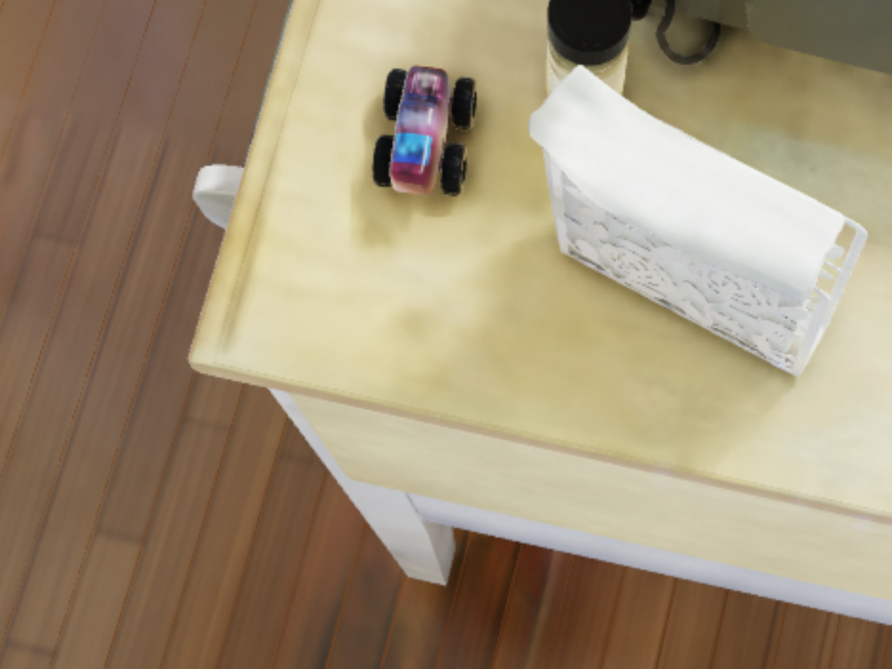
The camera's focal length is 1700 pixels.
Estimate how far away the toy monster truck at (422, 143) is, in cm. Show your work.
Physical size ≈ 7.4 cm
Edge pixels: (415, 194), (435, 66)
Size in the image = √((435 - 415)² + (194 - 66)²) = 130 px
Depth = focal length × physical size / size in the image = 1700 × 7.4 / 130 = 96.8 cm
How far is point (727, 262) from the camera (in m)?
0.806
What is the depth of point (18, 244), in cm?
191.9
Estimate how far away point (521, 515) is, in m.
1.209
